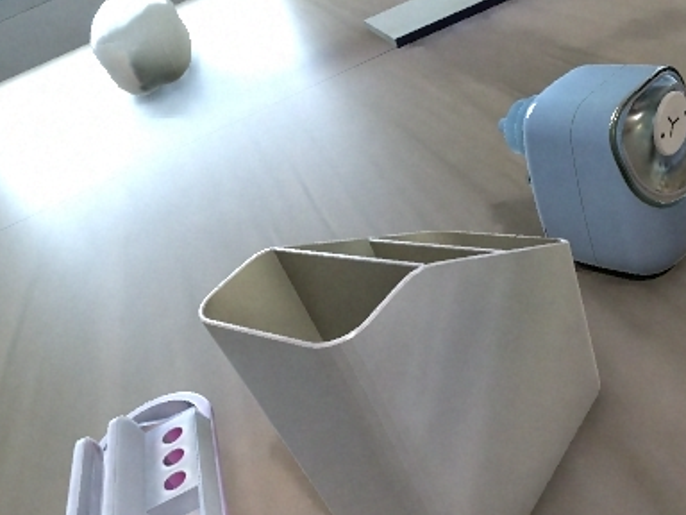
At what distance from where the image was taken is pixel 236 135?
75.9 centimetres

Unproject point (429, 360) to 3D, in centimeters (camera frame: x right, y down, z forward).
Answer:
(2.4, 2.8, 18.6)

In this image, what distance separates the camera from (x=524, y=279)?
8.61 inches

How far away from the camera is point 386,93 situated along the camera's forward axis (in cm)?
68.7

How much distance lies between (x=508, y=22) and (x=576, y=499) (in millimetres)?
599

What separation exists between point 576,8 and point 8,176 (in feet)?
2.459

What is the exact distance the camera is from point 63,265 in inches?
24.95

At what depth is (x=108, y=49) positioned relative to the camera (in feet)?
3.276

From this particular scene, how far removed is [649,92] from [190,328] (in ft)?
0.995

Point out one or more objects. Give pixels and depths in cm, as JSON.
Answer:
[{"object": "light blue pencil sharpener", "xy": [635, 145], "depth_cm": 28.1}, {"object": "white notebook", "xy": [404, 22], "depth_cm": 84.3}, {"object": "white pen holder", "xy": [334, 354], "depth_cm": 16.8}]

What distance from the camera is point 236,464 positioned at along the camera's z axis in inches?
12.90

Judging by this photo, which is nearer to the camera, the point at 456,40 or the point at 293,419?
the point at 293,419

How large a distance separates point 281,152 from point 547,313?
0.461 m

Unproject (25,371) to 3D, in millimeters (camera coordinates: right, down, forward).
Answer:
(-213, 78, 493)

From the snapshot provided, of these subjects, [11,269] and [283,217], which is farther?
[11,269]

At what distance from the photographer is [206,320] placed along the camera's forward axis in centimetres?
19.9

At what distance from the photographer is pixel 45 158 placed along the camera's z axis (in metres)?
0.996

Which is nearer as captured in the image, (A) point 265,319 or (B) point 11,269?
(A) point 265,319
